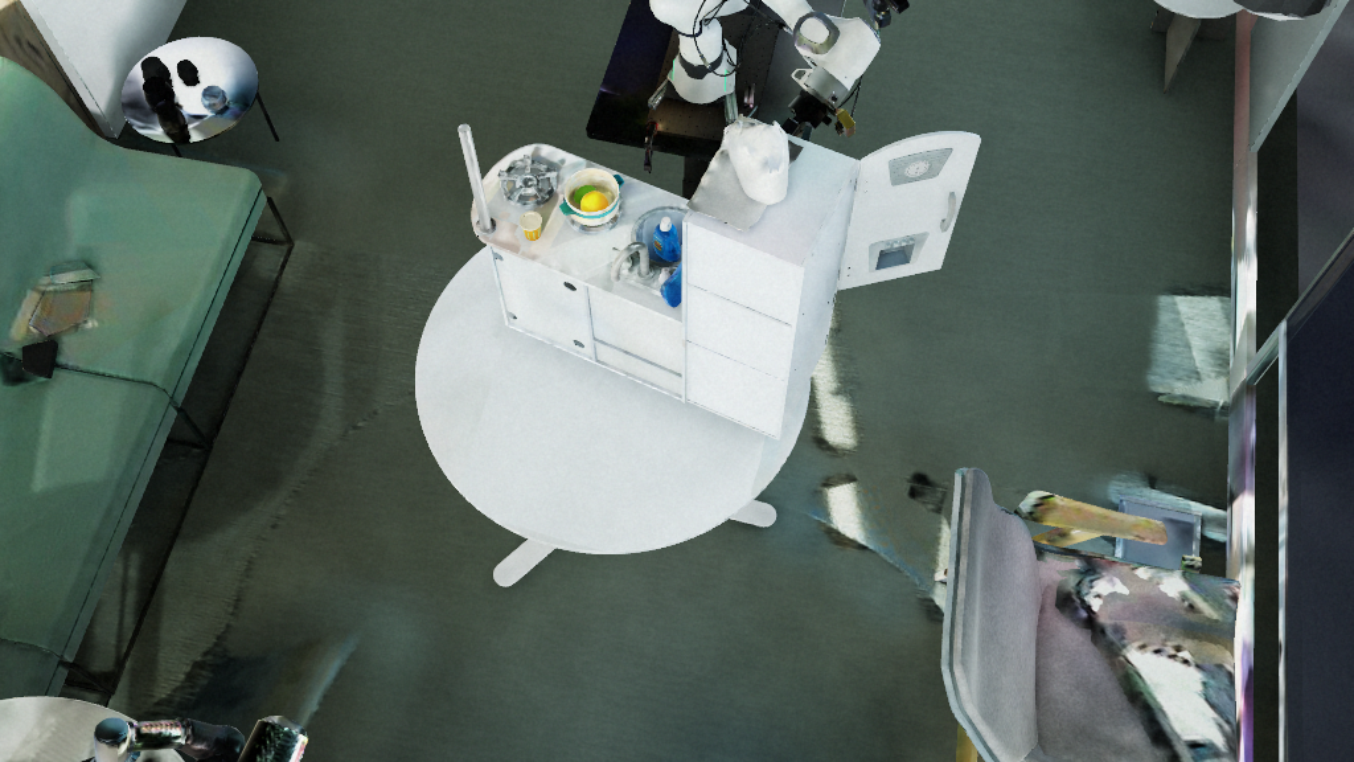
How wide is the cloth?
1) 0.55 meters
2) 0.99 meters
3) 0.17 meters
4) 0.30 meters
3
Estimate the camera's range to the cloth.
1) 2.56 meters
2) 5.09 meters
1
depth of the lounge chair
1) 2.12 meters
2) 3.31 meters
2
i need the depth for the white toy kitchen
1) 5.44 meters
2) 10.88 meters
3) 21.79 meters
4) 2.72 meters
4
